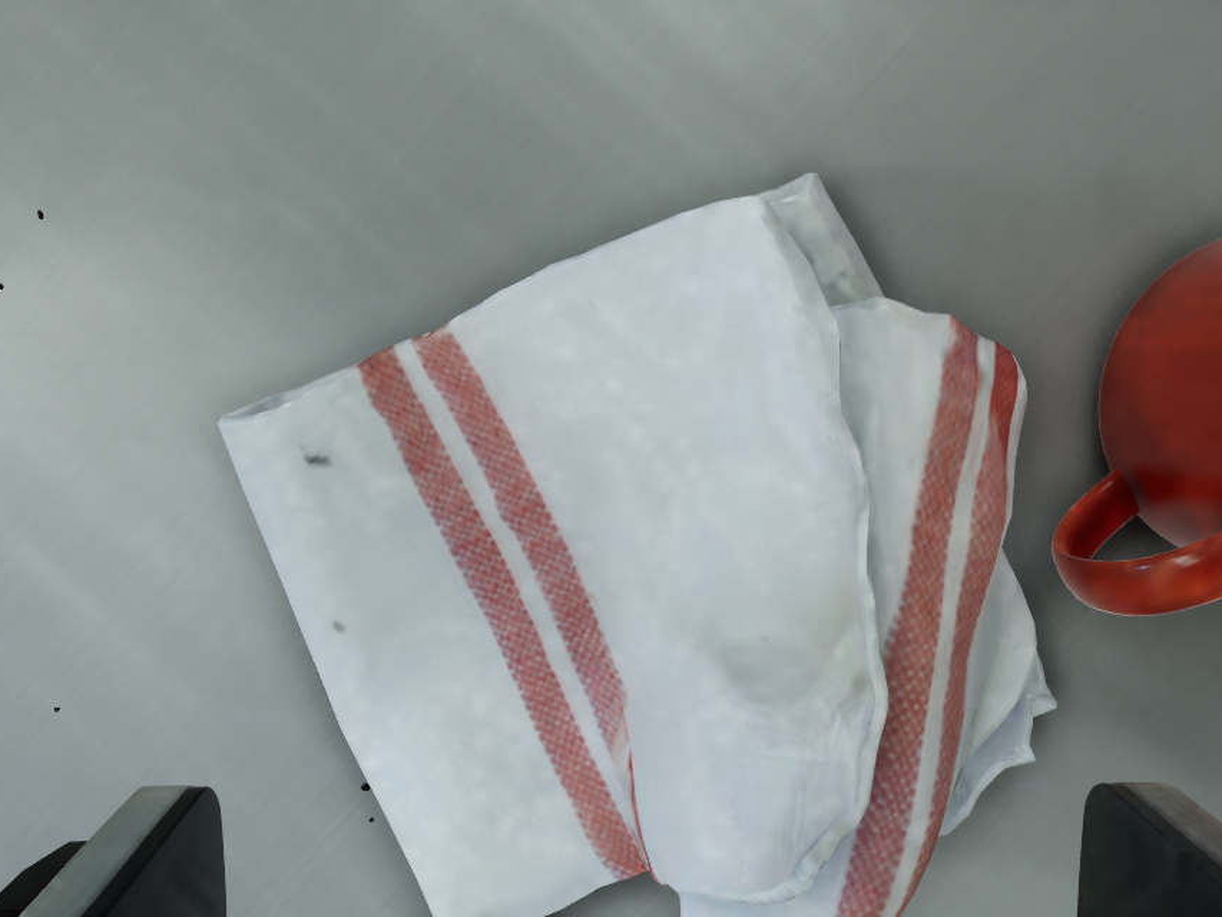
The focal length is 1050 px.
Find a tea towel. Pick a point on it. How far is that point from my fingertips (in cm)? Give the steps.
Where the fingertips would meet: at (645, 809), depth: about 11.8 cm
Tea towel: at (711, 619), depth: about 22.1 cm
Ahead = object depth - fingertip depth = 22.1 - 11.8 = 10.3 cm
Right of the fingertips: about 1.9 cm
Down from the fingertips: about -0.6 cm
Straight-line distance = sqrt(ahead^2 + right^2 + down^2) = sqrt(10.3^2 + 1.9^2 + (-0.6)^2) = 10.5 cm
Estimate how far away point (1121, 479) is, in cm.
24.1
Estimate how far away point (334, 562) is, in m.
0.23
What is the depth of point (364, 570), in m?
0.23
